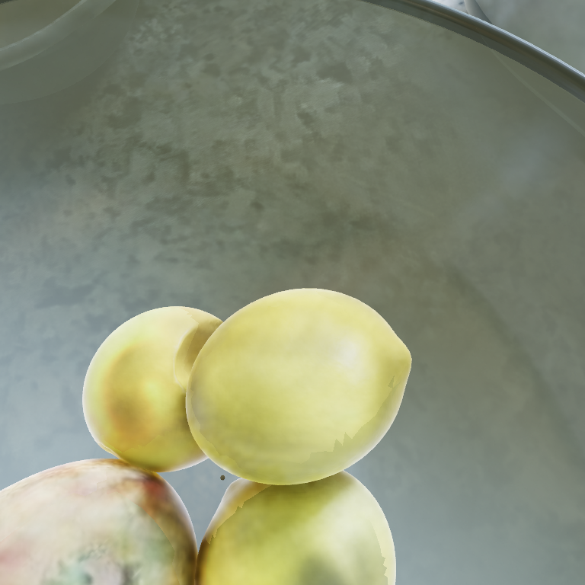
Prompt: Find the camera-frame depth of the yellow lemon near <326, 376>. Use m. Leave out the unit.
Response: 0.10

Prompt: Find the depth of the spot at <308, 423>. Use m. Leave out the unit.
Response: 0.09

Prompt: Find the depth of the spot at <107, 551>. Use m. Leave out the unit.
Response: 0.10

